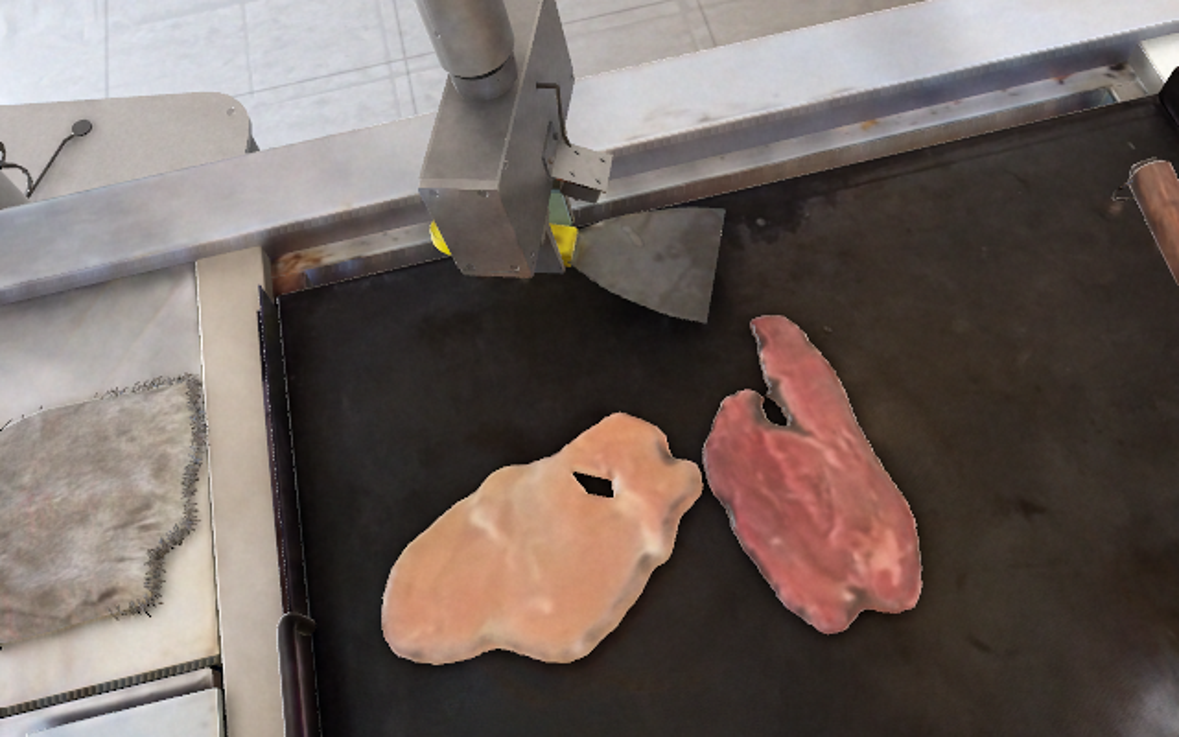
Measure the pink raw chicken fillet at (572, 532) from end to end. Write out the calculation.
Real size ≈ 19.5 cm
Edges: (426, 663), (668, 448)
Size in the image = √((668 - 426)² + (663 - 448)²) = 324 px
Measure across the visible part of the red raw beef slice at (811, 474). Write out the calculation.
Real size ≈ 10.2 cm
Edges: (729, 520), (869, 443)
Size in the image = √((869 - 729)² + (520 - 443)²) = 160 px
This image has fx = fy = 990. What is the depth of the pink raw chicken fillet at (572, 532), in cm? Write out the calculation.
Distance from the camera = focal length × real size / size in the image = 990 × 19.5 / 324 = 59.6 cm
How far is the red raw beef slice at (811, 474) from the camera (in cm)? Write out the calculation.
Distance from the camera = focal length × real size / size in the image = 990 × 10.2 / 160 = 63.1 cm
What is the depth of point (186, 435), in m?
0.658
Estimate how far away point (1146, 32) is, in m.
0.752
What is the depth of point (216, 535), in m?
0.632
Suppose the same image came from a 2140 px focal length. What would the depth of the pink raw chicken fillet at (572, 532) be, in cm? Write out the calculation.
Distance from the camera = focal length × real size / size in the image = 2140 × 19.5 / 324 = 128.8 cm
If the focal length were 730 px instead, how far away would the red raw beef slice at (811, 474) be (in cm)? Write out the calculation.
Distance from the camera = focal length × real size / size in the image = 730 × 10.2 / 160 = 46.5 cm
